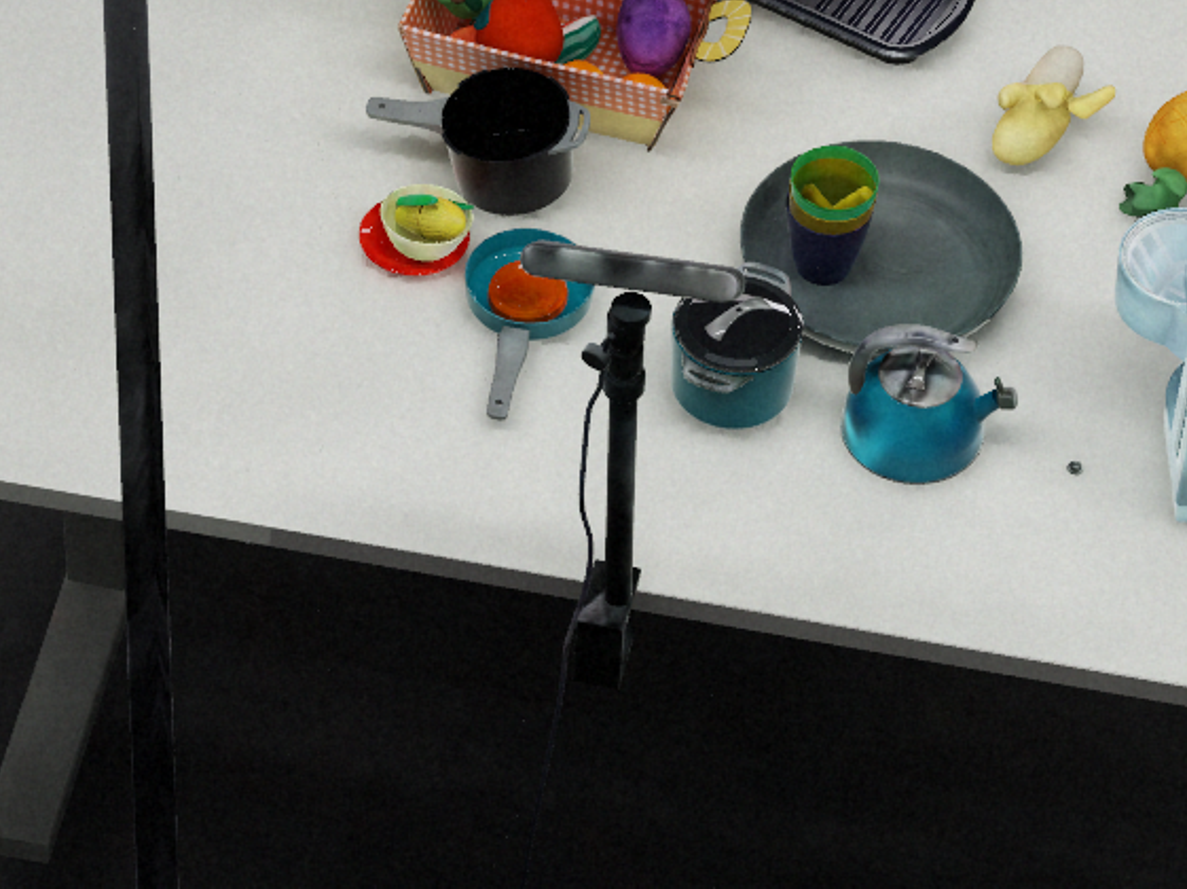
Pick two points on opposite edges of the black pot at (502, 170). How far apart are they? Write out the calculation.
True span ≈ 11.3 cm
Edges: (452, 162), (530, 69)
Apparent span = √((530 - 452)² + (162 - 69)²) = 121 px
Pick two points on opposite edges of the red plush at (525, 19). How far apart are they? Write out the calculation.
True span ≈ 7.2 cm
Edges: (484, 9), (562, 29)
Apparent span = √((562 - 484)² + (29 - 9)²) = 81 px
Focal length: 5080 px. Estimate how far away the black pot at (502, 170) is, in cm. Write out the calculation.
Distance from the camera = focal length · true span / apparent span = 5080 · 11.3 / 121 = 474.4 cm
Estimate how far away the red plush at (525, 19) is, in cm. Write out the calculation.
Distance from the camera = focal length · true span / apparent span = 5080 · 7.2 / 81 = 451.6 cm
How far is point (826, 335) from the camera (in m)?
4.401
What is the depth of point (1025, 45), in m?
4.706
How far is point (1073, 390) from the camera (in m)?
4.429
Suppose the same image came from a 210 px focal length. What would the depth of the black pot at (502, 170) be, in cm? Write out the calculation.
Distance from the camera = focal length · true span / apparent span = 210 · 11.3 / 121 = 19.6 cm
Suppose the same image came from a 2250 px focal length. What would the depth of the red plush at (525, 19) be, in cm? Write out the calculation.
Distance from the camera = focal length · true span / apparent span = 2250 · 7.2 / 81 = 200.0 cm
